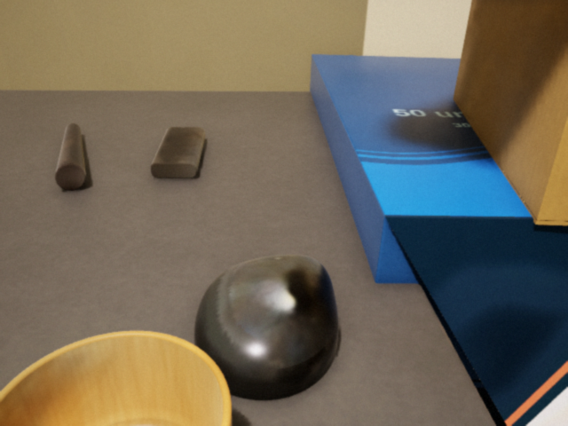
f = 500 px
<question>Check if the dark rectangular block located at <189, 141> is closer to camera than the grey-brown cylinder located at <68, 181>. Reply YES or NO.</question>
<answer>NO</answer>
<question>From where this photo was taken, how far away is the spot at <537, 9>?</question>
<answer>about 33.3 centimetres</answer>
<question>The spot at <461, 339> closer than 25 centimetres to the lens? Reply YES or NO.</question>
<answer>NO</answer>
<question>Estimate depth: the spot at <405, 151>.</question>
<answer>about 40.6 centimetres</answer>
